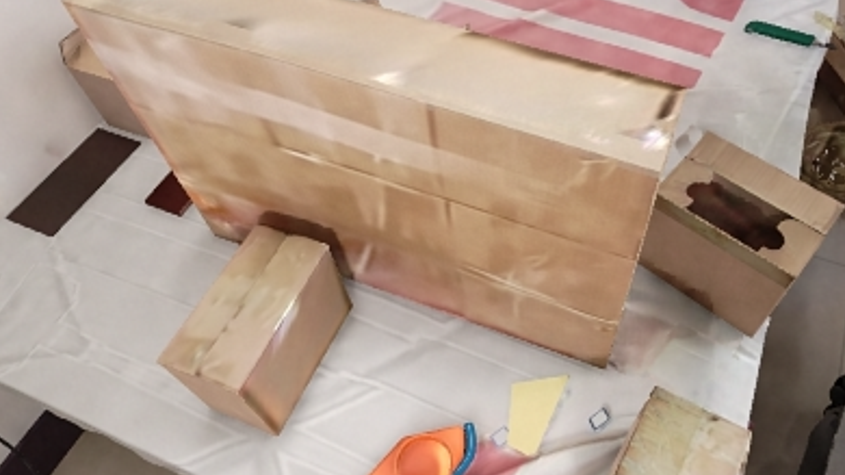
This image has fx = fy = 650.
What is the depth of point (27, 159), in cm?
105.4
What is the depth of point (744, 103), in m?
1.171
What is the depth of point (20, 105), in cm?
101.5
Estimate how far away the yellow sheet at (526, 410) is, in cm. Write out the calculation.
Physical size: about 9.7 cm
Edge pixels: (512, 446), (540, 379)
Size in the image = sqrt((540 - 512)^2 + (446 - 379)^2) = 73 px
Distance = focal length * physical size / size in the image = 650 * 9.7 / 73 = 86.4 cm
